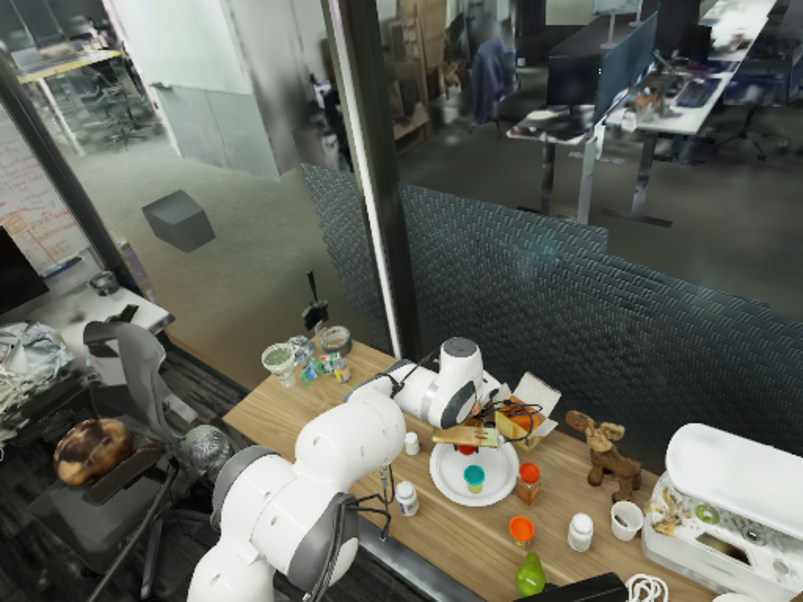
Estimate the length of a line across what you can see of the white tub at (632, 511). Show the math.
Actual size ≈ 7.8 cm
Opposite edges: (628, 501), (628, 540)
Apparent size = 540 - 501 = 39 px
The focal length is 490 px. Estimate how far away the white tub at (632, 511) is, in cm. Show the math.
Depth = focal length · actual size / apparent size = 490 · 7.8 / 39 = 98.0 cm
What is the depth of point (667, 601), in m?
0.95
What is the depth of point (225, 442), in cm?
198.6
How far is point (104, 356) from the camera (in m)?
1.98
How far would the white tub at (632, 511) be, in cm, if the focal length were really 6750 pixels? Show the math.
Depth = focal length · actual size / apparent size = 6750 · 7.8 / 39 = 1350.0 cm
